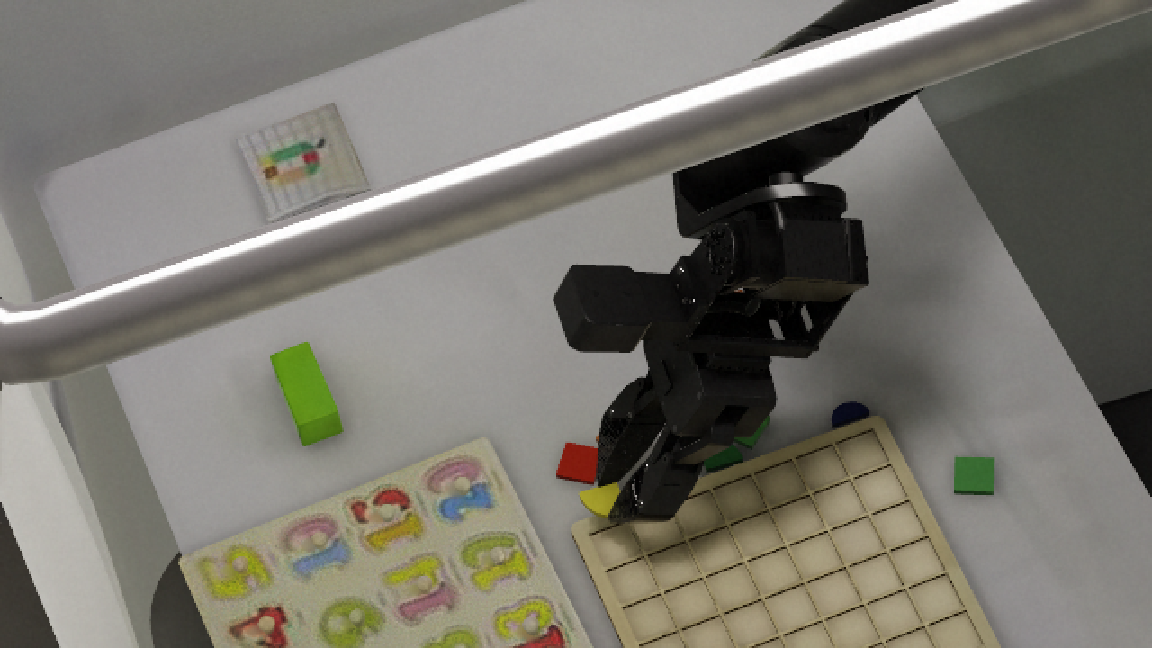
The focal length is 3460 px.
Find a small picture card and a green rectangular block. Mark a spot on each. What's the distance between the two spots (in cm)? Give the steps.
Small picture card: at (308, 141), depth ~ 251.7 cm
Green rectangular block: at (312, 418), depth ~ 235.4 cm
Difference across the image ~ 19.8 cm
Depth difference = 251.7 - 235.4 = 16.3 cm
Distance = sqrt(difference across the image**2 + depth difference**2) = sqrt(19.8**2 + 16.3**2) = 25.6 cm
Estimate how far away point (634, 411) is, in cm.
222.6
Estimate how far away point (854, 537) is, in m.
2.30
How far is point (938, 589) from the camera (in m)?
2.27
